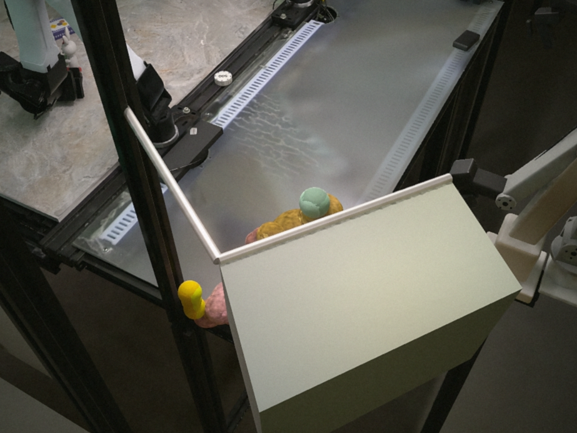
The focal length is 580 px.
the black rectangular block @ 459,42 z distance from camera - 1.4 meters.
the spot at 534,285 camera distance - 0.9 meters.
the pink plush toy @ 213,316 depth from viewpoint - 0.9 meters.
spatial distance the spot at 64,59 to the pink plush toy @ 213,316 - 0.6 meters.
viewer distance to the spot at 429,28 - 1.5 meters.
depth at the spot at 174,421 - 1.6 meters.
